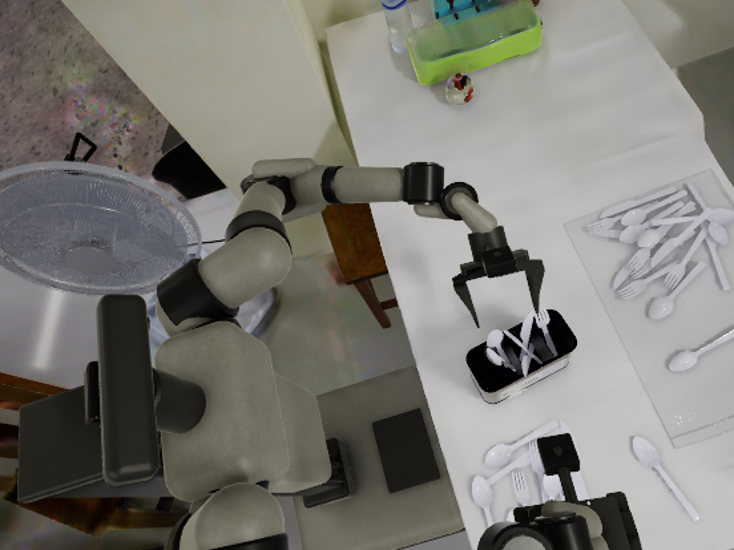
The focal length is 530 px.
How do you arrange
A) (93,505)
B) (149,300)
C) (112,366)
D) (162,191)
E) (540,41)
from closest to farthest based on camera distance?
(112,366)
(162,191)
(540,41)
(93,505)
(149,300)

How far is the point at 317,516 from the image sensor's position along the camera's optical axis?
4.903ft

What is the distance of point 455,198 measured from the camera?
782 mm

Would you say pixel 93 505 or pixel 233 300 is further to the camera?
pixel 93 505

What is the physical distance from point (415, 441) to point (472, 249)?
0.855m

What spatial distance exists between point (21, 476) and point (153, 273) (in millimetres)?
663

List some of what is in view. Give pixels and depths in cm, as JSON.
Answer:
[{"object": "green box", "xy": [446, 43], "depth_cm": 124.3}, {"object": "standing fan", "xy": [68, 231], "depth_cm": 106.0}, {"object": "clear plastic bag", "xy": [733, 389], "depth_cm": 89.6}, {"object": "white spoon", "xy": [653, 460], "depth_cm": 89.2}, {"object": "clear water bottle", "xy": [400, 25], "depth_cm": 128.0}]

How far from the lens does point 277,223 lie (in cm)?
73.8

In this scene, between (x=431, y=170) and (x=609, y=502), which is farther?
(x=431, y=170)

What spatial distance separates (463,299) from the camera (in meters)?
0.808

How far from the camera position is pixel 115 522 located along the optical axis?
1.426 metres

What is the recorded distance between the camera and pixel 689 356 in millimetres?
927

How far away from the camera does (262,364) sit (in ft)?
2.278

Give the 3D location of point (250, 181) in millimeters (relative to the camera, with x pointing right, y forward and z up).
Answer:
(-196, 910, 158)

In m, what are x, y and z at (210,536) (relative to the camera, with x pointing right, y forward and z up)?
(-0.138, 0.475, -0.231)

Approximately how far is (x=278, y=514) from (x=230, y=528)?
4.8 cm

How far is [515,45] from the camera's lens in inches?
49.06

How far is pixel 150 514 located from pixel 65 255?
0.867 meters
